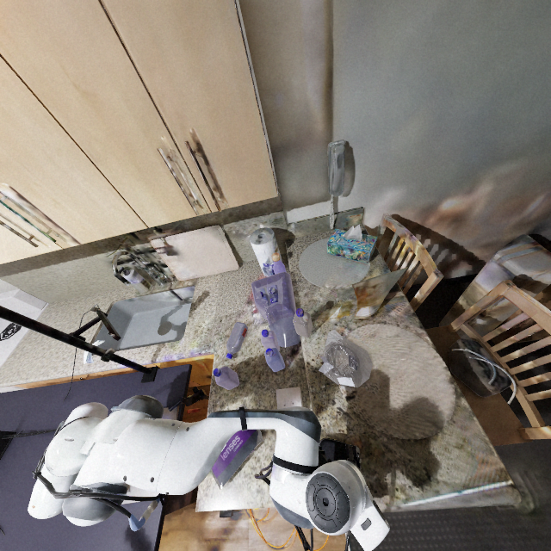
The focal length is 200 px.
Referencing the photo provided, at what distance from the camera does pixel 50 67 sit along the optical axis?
0.482 metres

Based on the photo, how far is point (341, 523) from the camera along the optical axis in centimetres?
32.0

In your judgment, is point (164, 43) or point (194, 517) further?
point (194, 517)

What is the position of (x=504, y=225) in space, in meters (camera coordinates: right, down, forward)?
(1.564, -0.339, 1.394)

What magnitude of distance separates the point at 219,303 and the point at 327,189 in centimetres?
90.7

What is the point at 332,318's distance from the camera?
3.027 ft

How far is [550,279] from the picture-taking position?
1.016 meters

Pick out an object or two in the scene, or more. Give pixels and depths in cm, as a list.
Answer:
- cabinet door (51, 174): 65.6 cm
- round woven placemat (408, 386): 70.3 cm
- clear bottle (238, 328): 105.5 cm
- plastic bag (355, 368): 74.2 cm
- wooden chair (493, 416): 82.2 cm

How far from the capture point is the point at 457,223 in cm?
134.7

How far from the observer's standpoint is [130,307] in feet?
5.207

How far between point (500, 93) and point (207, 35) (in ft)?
3.818

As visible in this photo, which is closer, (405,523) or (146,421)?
(146,421)

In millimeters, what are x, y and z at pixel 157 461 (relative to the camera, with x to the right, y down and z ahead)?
(-213, 337, 369)

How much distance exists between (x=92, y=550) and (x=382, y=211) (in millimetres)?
1956

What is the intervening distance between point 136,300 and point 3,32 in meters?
1.375

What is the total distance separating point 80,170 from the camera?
0.653m

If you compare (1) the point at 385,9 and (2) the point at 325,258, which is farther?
(2) the point at 325,258

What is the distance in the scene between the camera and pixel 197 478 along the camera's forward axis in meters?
0.377
